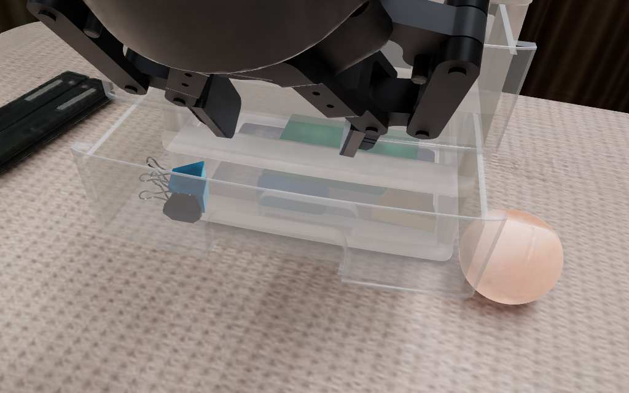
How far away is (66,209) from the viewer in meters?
0.389

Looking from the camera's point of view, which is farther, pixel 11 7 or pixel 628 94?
pixel 628 94

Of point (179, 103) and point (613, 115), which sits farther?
point (613, 115)

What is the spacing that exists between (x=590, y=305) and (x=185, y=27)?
0.337 metres

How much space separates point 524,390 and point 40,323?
11.43 inches

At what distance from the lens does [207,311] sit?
322 mm

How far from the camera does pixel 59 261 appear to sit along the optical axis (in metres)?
0.348

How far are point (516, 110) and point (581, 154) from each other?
0.087 meters

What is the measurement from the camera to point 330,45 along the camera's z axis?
0.465ft

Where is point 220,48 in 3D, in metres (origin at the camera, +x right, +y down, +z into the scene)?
(-0.019, -0.030, 0.103)

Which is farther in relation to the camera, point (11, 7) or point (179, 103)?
point (11, 7)

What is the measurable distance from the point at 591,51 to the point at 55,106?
906 mm

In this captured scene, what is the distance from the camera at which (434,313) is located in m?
0.328

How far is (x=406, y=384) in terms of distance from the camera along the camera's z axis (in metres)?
0.289

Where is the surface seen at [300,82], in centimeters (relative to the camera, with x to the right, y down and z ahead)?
(-0.4, -3.4, 14.9)

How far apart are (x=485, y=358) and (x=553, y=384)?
3.9 cm

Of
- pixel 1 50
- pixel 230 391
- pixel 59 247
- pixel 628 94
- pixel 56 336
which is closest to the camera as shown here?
pixel 230 391

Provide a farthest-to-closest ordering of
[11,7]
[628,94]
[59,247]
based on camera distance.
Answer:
[628,94] → [11,7] → [59,247]

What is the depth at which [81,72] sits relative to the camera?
55.8 cm

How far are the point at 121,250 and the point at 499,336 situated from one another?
0.261 meters

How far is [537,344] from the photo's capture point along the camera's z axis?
31.3 centimetres

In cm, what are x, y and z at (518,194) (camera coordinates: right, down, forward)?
(17.2, -0.1, 42.7)

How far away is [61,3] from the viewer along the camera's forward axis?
0.152 metres
